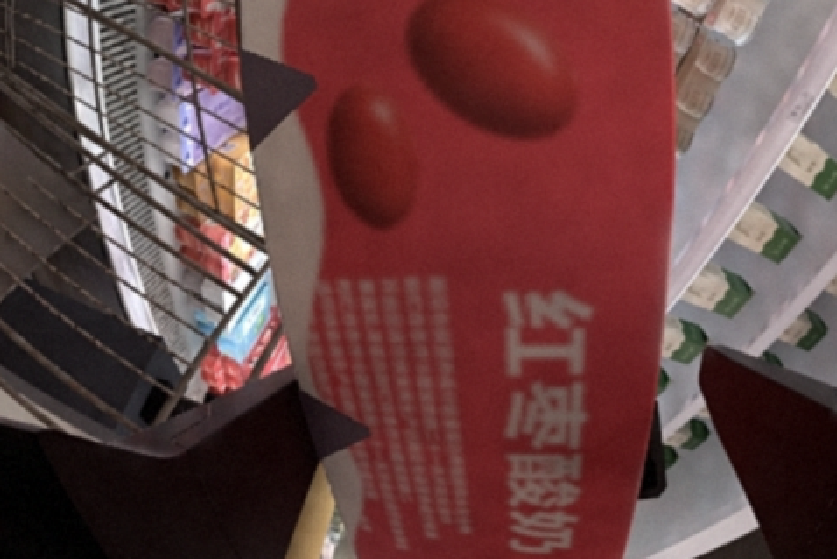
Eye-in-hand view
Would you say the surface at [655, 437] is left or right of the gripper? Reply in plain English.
With respect to the fingers, the surface at [655, 437] is located on the right.

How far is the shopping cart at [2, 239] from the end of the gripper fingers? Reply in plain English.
From the fingertips, the distance to the shopping cart at [2, 239] comes to 347 mm.

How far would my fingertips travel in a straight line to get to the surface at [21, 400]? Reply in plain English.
The separation between the fingertips and the surface at [21, 400] measures 273 mm.

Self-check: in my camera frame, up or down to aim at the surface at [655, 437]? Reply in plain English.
For the jaws to point directly at the surface at [655, 437], the camera frame direction is down.

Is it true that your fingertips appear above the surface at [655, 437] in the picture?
Yes.

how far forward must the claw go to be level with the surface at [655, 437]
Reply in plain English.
Ignoring sideways offset, the surface at [655, 437] is ahead of the fingertips along the gripper's axis by 109 mm.

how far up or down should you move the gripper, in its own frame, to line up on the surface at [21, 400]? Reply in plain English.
The up/down move of the end effector in its own frame that lines it up with the surface at [21, 400] is 51 mm down.

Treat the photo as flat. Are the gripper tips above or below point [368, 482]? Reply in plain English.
The gripper tips appear above point [368, 482] in the photo.

